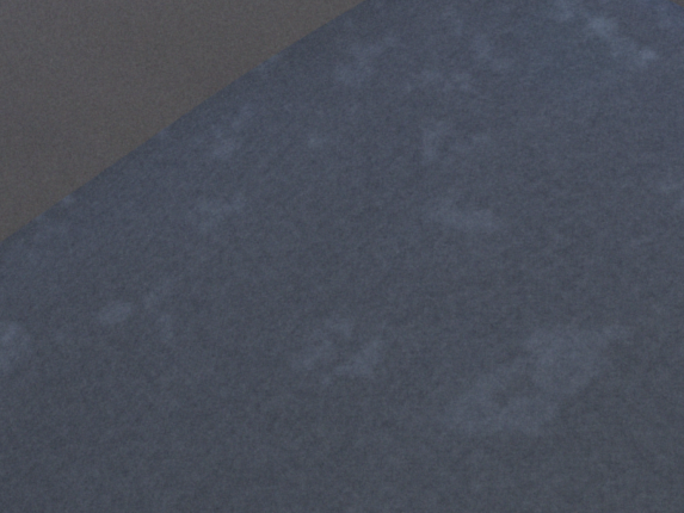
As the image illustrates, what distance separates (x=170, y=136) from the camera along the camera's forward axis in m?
0.70

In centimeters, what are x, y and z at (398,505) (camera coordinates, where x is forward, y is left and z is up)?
(50.7, -0.9, -4.2)

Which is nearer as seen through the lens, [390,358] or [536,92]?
[390,358]

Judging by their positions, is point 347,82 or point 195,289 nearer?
point 195,289

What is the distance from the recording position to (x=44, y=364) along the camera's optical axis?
62.2 cm

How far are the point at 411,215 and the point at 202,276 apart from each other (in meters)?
0.05

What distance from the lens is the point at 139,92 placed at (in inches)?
37.47

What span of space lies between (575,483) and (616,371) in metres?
0.02

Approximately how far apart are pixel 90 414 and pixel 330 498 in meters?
0.09

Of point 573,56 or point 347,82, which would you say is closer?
point 573,56

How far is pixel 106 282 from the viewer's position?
0.64 m

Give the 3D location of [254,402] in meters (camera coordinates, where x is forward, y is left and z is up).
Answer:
(0.552, 0.016, -0.027)

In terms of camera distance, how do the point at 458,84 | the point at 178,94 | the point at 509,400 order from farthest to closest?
the point at 178,94, the point at 458,84, the point at 509,400

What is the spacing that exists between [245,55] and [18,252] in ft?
0.90

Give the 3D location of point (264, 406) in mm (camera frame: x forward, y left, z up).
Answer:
(549, 14, -27)

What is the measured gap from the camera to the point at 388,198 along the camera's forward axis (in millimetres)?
583

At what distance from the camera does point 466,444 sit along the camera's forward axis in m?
0.51

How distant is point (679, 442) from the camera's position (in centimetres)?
48.3

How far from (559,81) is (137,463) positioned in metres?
0.11

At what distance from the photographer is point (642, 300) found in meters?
0.51

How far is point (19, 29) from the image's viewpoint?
38.22 inches

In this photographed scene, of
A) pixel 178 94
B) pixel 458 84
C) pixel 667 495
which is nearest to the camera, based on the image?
pixel 667 495

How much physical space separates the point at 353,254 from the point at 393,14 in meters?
0.13
